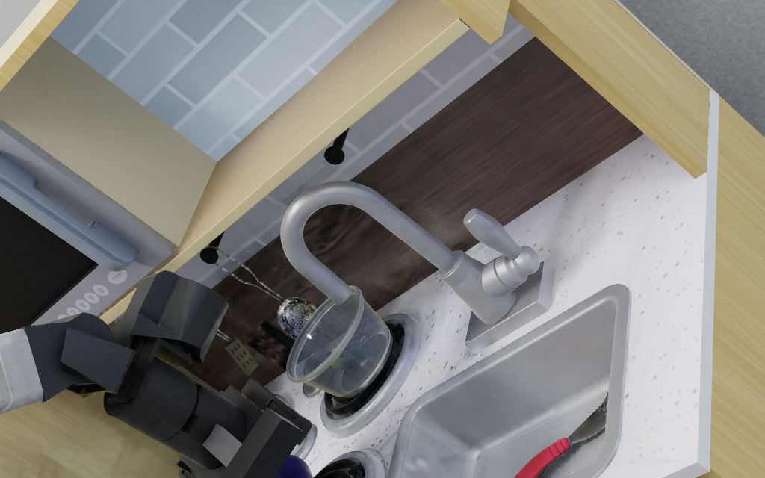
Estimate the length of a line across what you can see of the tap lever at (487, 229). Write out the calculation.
Actual size ≈ 5.6 cm
Opposite edges: (467, 212), (518, 256)
Size in the image = √((518 − 467)² + (256 − 212)²) = 67 px
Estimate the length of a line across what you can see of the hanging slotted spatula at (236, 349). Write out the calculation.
Actual size ≈ 4.9 cm
Opposite edges: (223, 333), (253, 370)
Size in the image = √((253 − 223)² + (370 − 333)²) = 48 px
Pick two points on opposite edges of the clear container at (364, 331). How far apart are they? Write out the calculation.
Actual size ≈ 9.0 cm
Opposite edges: (316, 388), (370, 306)
Size in the image = √((370 − 316)² + (388 − 306)²) = 98 px
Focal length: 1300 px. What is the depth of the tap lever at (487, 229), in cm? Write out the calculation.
Depth = focal length × actual size / size in the image = 1300 × 5.6 / 67 = 108.7 cm
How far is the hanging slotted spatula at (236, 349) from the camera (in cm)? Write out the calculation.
Depth = focal length × actual size / size in the image = 1300 × 4.9 / 48 = 132.7 cm
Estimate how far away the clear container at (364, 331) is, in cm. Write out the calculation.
Depth = focal length × actual size / size in the image = 1300 × 9.0 / 98 = 119.4 cm
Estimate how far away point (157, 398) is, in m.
1.00
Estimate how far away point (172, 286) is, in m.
1.03
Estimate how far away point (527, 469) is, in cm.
104.1
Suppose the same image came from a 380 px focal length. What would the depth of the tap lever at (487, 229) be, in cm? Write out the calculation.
Depth = focal length × actual size / size in the image = 380 × 5.6 / 67 = 31.8 cm
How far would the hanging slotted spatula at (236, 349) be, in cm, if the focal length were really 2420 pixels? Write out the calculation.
Depth = focal length × actual size / size in the image = 2420 × 4.9 / 48 = 247.0 cm
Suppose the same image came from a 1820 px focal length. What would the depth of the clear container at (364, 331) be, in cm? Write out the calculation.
Depth = focal length × actual size / size in the image = 1820 × 9.0 / 98 = 167.1 cm
